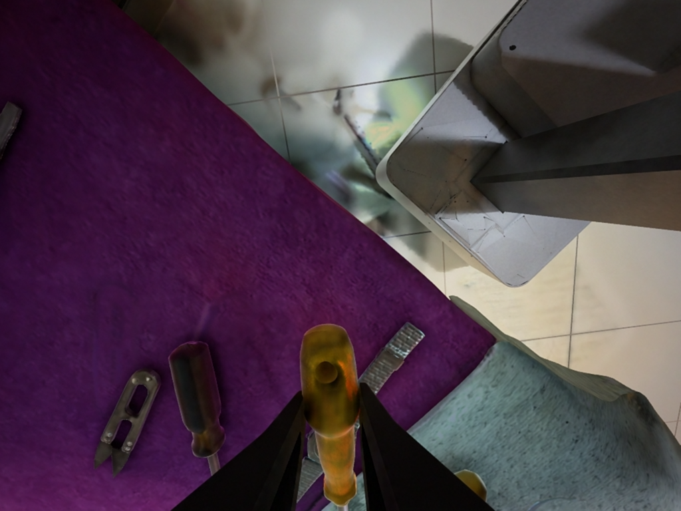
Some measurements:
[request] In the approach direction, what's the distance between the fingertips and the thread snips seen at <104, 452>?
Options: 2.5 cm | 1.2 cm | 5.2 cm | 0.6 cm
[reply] 5.2 cm
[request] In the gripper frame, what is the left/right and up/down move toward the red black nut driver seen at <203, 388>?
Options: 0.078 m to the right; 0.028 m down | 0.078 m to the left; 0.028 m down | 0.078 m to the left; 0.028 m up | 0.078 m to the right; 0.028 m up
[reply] 0.078 m to the left; 0.028 m down
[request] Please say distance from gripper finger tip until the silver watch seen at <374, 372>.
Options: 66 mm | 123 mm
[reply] 66 mm
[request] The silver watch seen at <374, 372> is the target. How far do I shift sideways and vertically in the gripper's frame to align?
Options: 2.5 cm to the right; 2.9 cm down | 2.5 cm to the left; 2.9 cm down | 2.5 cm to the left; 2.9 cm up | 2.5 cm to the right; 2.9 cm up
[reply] 2.5 cm to the right; 2.9 cm down
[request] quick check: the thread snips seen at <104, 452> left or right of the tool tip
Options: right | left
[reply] left
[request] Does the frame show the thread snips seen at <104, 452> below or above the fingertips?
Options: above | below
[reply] below
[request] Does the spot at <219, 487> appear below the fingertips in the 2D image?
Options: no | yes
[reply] yes
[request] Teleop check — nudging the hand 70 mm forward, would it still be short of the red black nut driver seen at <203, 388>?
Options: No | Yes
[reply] No
